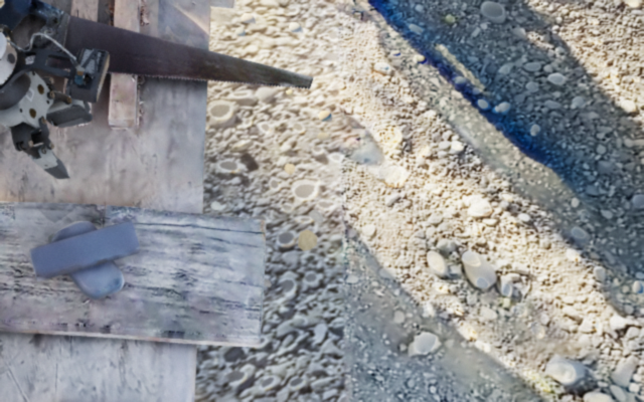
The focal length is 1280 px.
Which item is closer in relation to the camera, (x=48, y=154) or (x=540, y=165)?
(x=48, y=154)

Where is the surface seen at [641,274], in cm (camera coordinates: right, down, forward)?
(70.8, 16.4, 283.6)

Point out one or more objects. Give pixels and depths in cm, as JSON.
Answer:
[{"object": "long grey whetstone", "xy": [116, 237], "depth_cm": 180.1}, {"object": "handsaw", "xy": [161, 62], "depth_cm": 203.3}]

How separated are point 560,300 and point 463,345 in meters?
0.25

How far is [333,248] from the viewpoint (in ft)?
9.15

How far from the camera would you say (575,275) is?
2820 mm

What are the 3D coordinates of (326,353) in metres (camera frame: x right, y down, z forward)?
(0.009, 0.317, 2.663)

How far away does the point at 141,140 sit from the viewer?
198.1 centimetres

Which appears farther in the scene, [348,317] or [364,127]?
[364,127]

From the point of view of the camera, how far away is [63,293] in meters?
1.79

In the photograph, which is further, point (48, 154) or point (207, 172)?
point (207, 172)

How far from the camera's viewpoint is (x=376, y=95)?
9.897 ft

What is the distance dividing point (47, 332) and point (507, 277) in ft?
4.21

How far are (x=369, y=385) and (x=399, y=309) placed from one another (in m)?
0.19

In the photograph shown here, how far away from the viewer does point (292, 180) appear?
2.87 meters

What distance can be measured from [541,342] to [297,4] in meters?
1.03

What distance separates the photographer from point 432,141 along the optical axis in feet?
9.74

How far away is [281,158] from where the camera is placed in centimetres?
289.5
